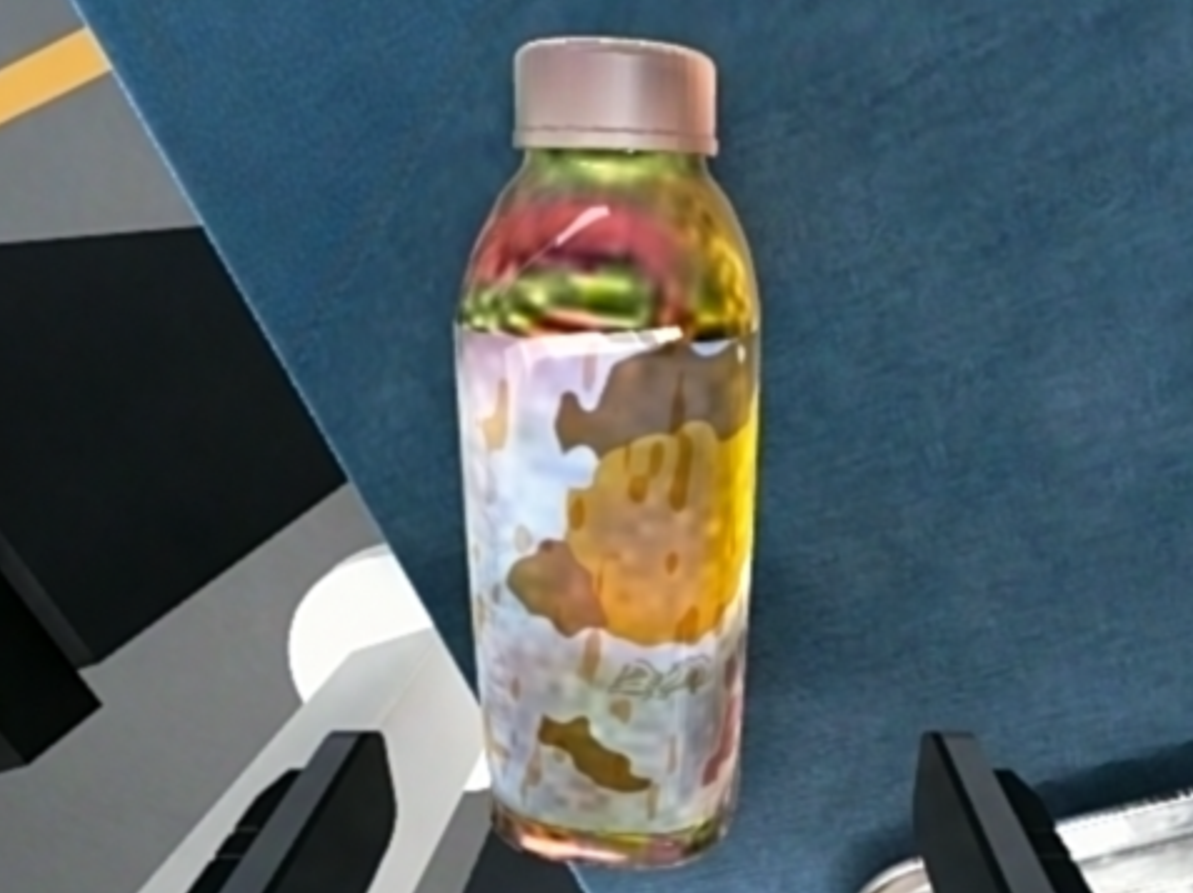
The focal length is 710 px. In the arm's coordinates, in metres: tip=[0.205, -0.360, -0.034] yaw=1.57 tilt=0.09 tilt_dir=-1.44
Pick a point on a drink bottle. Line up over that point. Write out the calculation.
Drink bottle: pixel (591, 771)
Going straight down, the gripper lands at: (671, 662)
Error right in the picture: about -0.018 m
Error up in the picture: about -0.028 m
Picture right, in the arm's axes = (cos(yaw), sin(yaw)) = (cos(1.57), sin(1.57)) = (0.001, 1.000)
Picture up, in the arm's axes = (-sin(yaw), cos(yaw)) = (-1.000, 0.001)
Move = error right * picture right + error up * picture up = -0.018 * (0.001, 1.000) + (-0.028) * (-1.000, 0.001) = (0.028, -0.018) m
Goal = tip + move = (0.205, -0.360) + (0.028, -0.018) = (0.233, -0.378) m
Length of the move = sqrt(0.028^2 + (-0.018)^2) = 0.033 m
Lined up before the move (within 0.02 m)? 0.033 >= 0.02, so no
